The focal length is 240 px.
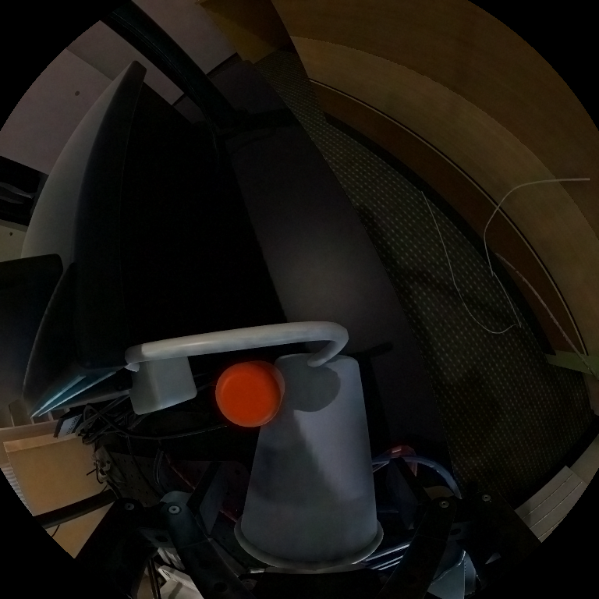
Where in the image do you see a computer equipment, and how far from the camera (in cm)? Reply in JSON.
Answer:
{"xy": [74, 233], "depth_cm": 6.0}

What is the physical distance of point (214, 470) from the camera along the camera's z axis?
0.087 m

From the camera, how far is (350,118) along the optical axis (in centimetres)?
75.8

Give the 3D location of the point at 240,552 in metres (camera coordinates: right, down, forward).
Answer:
(-0.068, 0.292, 0.153)

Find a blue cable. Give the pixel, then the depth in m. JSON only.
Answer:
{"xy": [419, 458], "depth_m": 0.123}

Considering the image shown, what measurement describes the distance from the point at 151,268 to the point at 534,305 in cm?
96.4

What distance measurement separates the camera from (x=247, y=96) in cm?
21.8

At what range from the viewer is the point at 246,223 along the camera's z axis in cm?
19.3

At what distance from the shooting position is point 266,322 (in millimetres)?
178

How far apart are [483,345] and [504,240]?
1.274 ft

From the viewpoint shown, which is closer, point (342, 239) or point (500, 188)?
point (342, 239)

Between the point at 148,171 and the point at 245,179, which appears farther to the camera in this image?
the point at 245,179

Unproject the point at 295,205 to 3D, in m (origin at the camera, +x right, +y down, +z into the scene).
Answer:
(-0.003, -0.075, 0.179)

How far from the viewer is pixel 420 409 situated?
13.6cm

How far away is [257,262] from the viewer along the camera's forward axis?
185 millimetres

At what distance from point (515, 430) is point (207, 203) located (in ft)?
3.989

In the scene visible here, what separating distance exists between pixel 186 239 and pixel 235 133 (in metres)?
0.142

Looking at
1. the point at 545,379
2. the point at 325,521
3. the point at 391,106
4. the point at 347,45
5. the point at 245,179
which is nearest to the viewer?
the point at 325,521

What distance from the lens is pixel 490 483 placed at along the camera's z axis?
1.815ft
